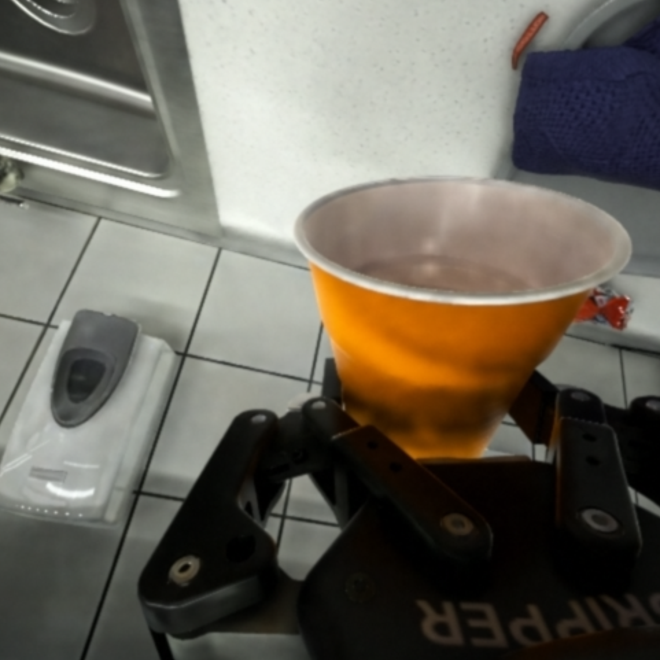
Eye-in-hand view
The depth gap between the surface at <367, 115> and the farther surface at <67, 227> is 24 cm.
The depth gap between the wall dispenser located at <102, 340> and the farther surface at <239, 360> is 13 cm.
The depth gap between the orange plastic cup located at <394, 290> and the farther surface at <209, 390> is 47 cm.
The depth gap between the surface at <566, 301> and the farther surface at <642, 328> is 55 cm.
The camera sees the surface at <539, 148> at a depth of 31 cm.
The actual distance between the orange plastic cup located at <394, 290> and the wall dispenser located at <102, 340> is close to 47 cm.
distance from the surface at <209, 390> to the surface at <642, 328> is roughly 76 cm
